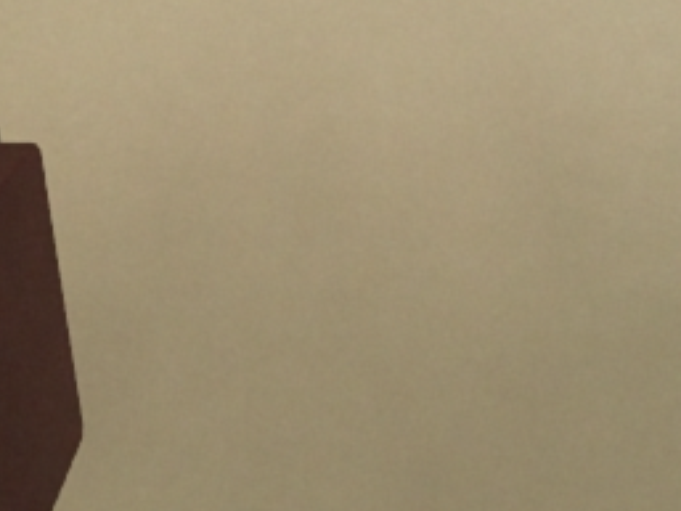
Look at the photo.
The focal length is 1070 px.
Q: What's the distance from my viewpoint to the point at (54, 271)?
a: 13.2 cm
b: 7.2 cm
A: b
Q: I'm checking: the point at (14, 231) further than 8.5 cm from the camera?
a: No
b: Yes
A: a
Q: What is the distance between the camera and the point at (22, 284)?
a: 6.6 cm
b: 4.0 cm
A: a
Q: Tell me the distance from the camera to the point at (35, 324).
a: 2.3 cm
b: 6.9 cm
c: 4.0 cm
A: b
Q: the depth at the point at (19, 210)?
a: 3.0 cm
b: 14.3 cm
c: 31.5 cm
d: 6.5 cm
A: d
Q: What is the Euclidean distance between the point at (54, 271) and the point at (22, 284)?
A: 0.6 cm
Q: I need the actual distance from the point at (35, 324) to the point at (19, 210), not the on-screen one.
A: 0.8 cm
Q: Please tell me the depth of the point at (1, 454) as seen from the camera.
a: 2.9 cm
b: 1.3 cm
c: 6.4 cm
A: c
